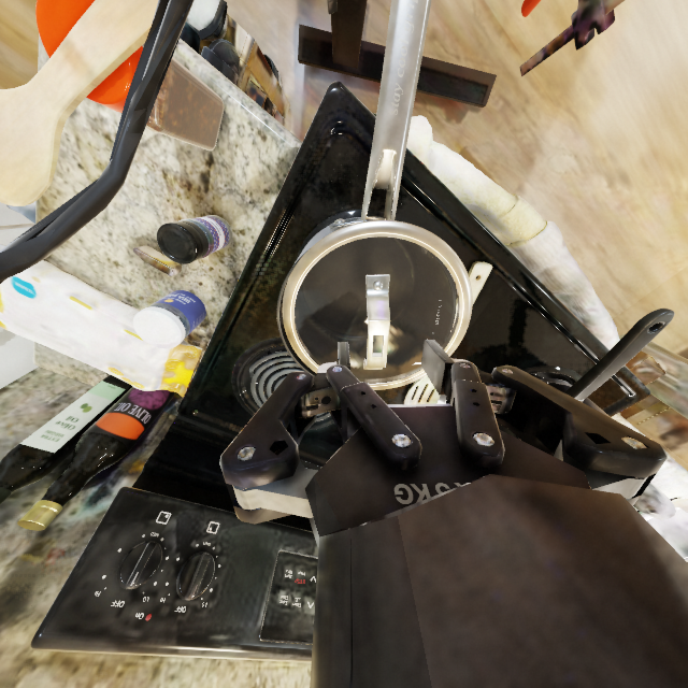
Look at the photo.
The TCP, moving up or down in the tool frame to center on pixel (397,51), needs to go 0.180 m up.
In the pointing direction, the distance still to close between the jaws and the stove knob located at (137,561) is 0.017 m.
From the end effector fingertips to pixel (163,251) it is 0.272 m.
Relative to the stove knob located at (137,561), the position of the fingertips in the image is higher.
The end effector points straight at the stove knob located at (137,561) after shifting 0.298 m left and 0.309 m down.
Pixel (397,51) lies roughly 0.187 m from the fingertips.
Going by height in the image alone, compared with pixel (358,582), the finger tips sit higher.
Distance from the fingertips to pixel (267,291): 0.242 m.
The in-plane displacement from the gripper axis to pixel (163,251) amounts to 0.229 m left and 0.063 m up.
